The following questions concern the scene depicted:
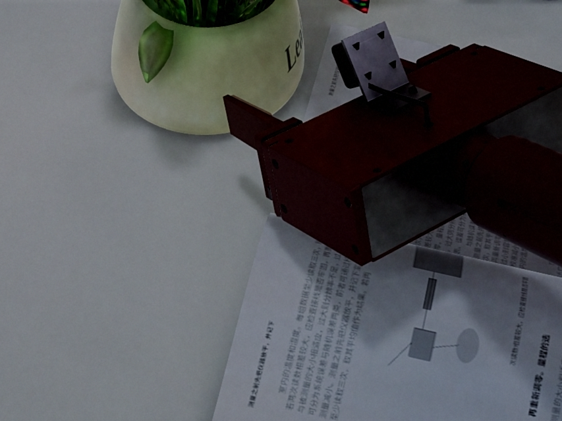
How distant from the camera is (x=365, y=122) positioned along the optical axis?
678mm

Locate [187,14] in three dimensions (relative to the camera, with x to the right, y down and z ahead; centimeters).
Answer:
(-5.4, -11.4, 79.6)

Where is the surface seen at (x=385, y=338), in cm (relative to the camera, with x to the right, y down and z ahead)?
(5.3, 6.5, 69.8)

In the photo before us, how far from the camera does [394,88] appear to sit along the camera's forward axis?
0.699 meters

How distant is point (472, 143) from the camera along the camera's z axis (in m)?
0.648

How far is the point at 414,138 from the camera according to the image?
2.149ft

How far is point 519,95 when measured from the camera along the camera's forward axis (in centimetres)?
67.5

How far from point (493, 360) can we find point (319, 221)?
0.388 ft

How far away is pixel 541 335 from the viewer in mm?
699

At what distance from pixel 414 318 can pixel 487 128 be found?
107 mm

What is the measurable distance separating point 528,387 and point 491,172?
0.422 ft

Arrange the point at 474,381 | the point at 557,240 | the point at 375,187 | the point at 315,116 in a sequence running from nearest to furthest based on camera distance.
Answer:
the point at 557,240, the point at 375,187, the point at 474,381, the point at 315,116

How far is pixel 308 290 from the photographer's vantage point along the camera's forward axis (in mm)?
706

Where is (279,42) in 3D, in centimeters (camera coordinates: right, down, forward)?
(-0.1, -9.9, 80.7)

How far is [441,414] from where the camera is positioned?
687 mm

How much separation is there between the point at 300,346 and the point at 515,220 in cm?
14.4

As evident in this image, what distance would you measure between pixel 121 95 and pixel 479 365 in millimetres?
280

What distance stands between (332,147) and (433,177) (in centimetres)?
5.1

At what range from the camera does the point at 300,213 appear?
674mm

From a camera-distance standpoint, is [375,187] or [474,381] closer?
[375,187]

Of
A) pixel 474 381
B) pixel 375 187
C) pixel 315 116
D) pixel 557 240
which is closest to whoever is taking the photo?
pixel 557 240

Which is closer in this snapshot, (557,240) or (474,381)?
(557,240)

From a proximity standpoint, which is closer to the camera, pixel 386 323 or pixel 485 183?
pixel 485 183
